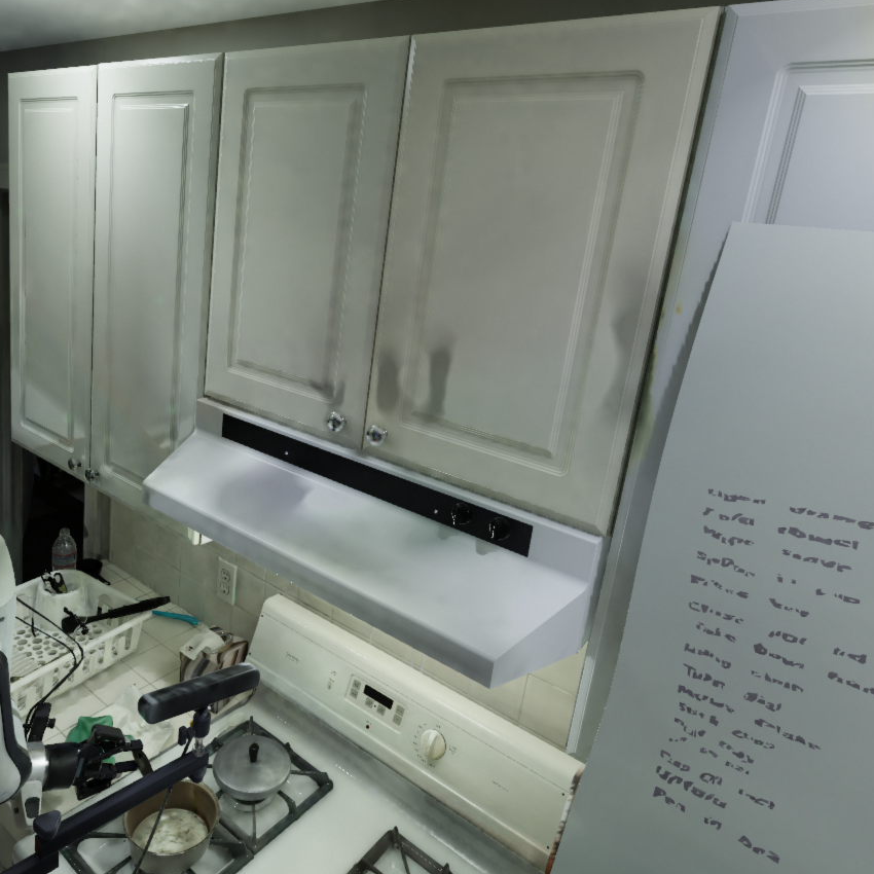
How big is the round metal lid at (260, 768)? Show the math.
True span ≈ 15.6 cm
Edge pixels: (211, 768), (290, 768)
Span in the image = 290 - 211 = 79 px
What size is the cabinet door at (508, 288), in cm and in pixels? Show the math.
True span ≈ 59.0 cm
Edge pixels: (466, 487), (567, 20)
Span in the image = √((567 - 466)² + (487 - 20)²) = 478 px
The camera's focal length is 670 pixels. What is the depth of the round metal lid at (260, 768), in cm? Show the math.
Depth = focal length × true span / span in the image = 670 × 15.6 / 79 = 132.3 cm
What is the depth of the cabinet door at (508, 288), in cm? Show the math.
Depth = focal length × true span / span in the image = 670 × 59.0 / 478 = 82.7 cm
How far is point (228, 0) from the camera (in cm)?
138.5
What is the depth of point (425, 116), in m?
0.898
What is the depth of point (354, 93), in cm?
96.9
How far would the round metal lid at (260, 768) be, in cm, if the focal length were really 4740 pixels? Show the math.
Depth = focal length × true span / span in the image = 4740 × 15.6 / 79 = 936.0 cm
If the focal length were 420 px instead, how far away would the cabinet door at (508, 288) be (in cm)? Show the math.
Depth = focal length × true span / span in the image = 420 × 59.0 / 478 = 51.8 cm
